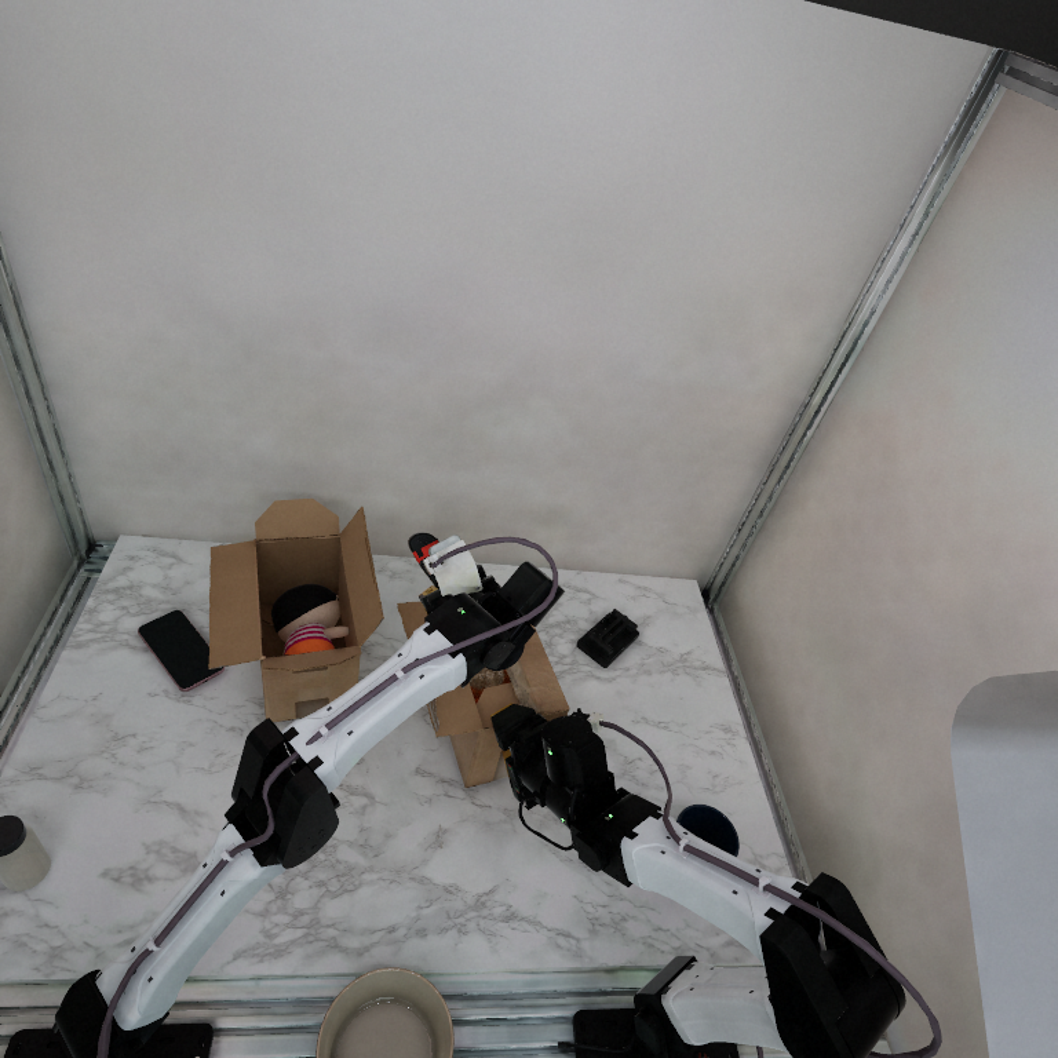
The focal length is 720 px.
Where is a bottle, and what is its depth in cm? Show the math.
Position in the image: (25, 860)
Edges: (8, 888), (40, 841)
Apparent size = √((40 − 8)² + (888 − 841)²) = 57 px
Physical size ≈ 6.5 cm
Depth = focal length × physical size ÷ apparent size = 720 × 6.5 ÷ 57 = 82.1 cm
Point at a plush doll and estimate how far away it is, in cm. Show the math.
Position in the image: (299, 612)
Edges: (275, 630), (340, 609)
Apparent size = √((340 − 275)² + (630 − 609)²) = 68 px
Physical size ≈ 10.4 cm
Depth = focal length × physical size ÷ apparent size = 720 × 10.4 ÷ 68 = 110.1 cm
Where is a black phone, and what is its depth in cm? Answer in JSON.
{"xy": [167, 630], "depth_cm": 114.8}
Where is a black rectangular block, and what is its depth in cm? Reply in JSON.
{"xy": [602, 635], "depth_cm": 128.9}
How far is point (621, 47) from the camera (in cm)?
83.2
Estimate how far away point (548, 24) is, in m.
0.811
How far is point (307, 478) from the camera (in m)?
1.235
